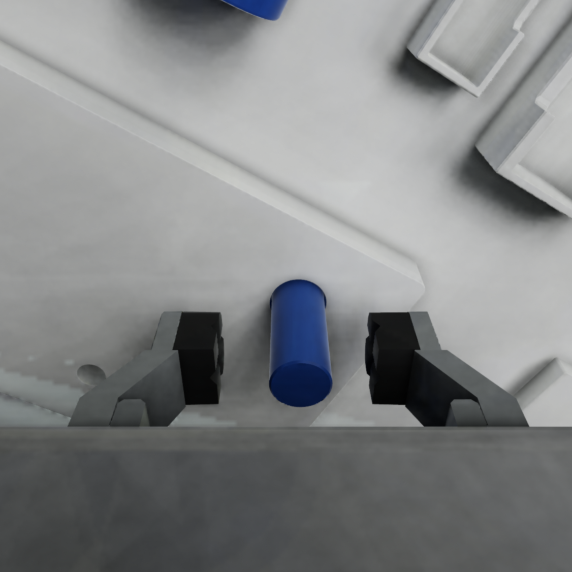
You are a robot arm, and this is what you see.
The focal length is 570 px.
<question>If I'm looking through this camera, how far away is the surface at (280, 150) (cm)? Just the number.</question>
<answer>15.8</answer>
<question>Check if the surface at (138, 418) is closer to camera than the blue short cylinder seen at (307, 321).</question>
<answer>Yes</answer>
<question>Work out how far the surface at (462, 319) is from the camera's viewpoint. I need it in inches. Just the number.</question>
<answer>7.5</answer>
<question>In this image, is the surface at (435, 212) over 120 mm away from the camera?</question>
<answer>Yes</answer>
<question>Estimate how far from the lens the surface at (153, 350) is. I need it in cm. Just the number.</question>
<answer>12.9</answer>
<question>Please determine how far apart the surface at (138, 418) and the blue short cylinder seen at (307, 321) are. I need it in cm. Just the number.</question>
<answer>5.5</answer>
